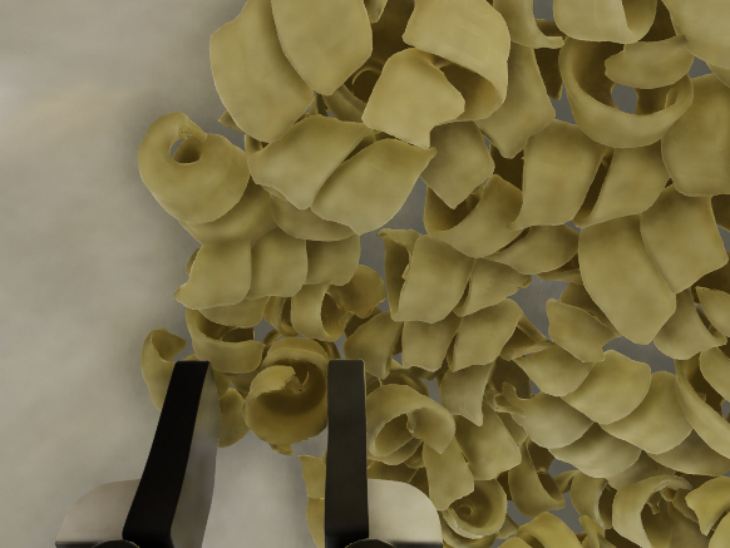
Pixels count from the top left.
the point at <404, 44> left or right of hand = right
the point at <241, 345> offset left or right of the gripper (centimeters; count right as positive) = -0.8
the point at <311, 225> side-to-side offset relative to the gripper (centimeters; positive means right) = 0.9
